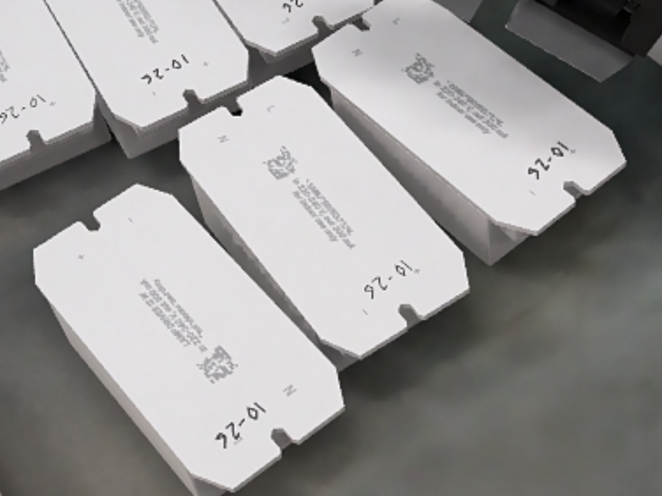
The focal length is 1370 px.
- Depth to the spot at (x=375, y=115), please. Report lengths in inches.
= 13.6
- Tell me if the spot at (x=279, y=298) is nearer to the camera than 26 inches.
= yes
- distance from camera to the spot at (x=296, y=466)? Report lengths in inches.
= 12.4
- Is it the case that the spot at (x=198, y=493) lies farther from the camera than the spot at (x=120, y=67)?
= no
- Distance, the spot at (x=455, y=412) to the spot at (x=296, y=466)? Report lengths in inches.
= 1.5
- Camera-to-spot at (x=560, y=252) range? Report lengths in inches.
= 13.5
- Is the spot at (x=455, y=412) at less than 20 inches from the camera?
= yes
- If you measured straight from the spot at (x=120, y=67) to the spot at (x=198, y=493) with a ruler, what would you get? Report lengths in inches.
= 4.8
